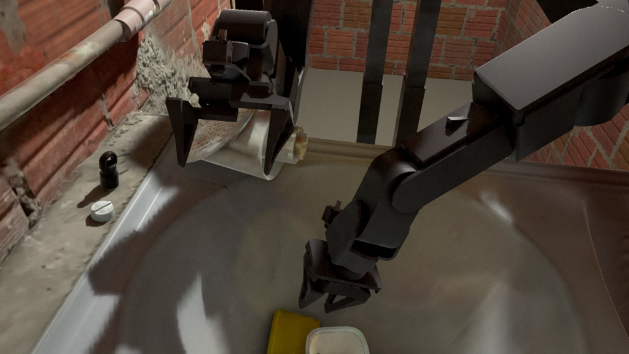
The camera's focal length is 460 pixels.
The beige wall pipes near (17, 102) lies at roughly 44 centimetres from the camera.
Seen from the camera, of the small white cap near (101, 209) and point (515, 94) the further one is the small white cap near (101, 209).
Given point (233, 33) and point (201, 128), the farther one from the lens is point (201, 128).
The camera sees point (254, 106) at a depth of 53 centimetres.
In this photo, of point (580, 43) and point (548, 7), the one closer to the camera is point (580, 43).
The depth of point (249, 26) is 56 centimetres.
